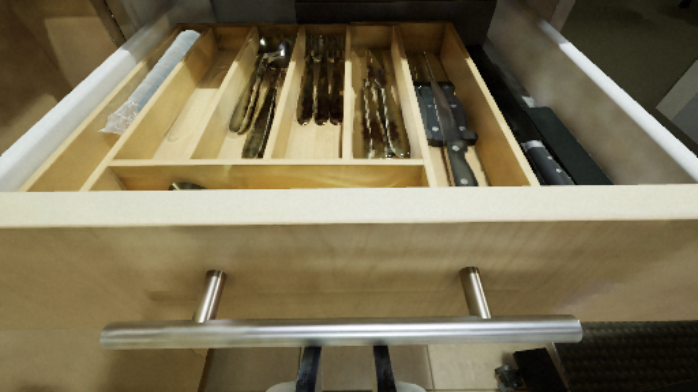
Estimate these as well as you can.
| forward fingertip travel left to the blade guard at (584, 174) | 126mm |
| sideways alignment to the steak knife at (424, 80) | 93mm to the right |
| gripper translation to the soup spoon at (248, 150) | 88mm to the left / 107mm up / 139mm forward |
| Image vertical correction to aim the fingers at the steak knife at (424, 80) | up |
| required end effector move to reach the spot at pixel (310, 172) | 28mm to the left / 88mm up / 93mm forward |
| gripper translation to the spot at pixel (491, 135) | 125mm to the right / 119mm up / 134mm forward |
